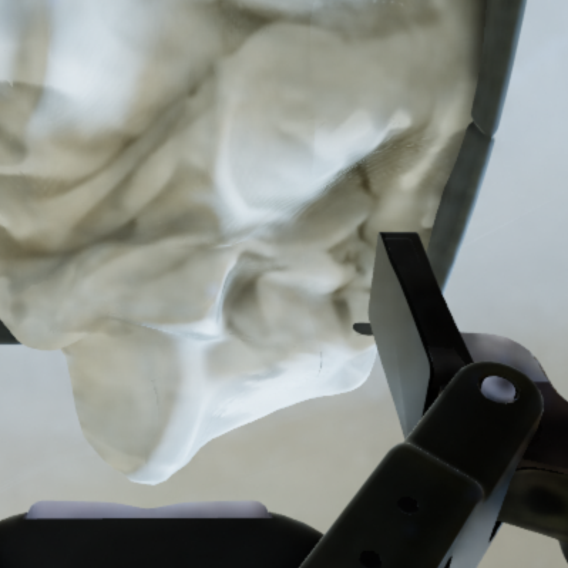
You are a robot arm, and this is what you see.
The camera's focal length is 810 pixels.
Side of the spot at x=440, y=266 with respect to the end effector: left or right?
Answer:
Right
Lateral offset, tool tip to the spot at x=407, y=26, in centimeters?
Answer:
Right by 6.9 cm
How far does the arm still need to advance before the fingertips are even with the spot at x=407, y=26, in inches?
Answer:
Roughly 2.8 in
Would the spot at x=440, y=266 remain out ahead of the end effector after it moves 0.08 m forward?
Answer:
No
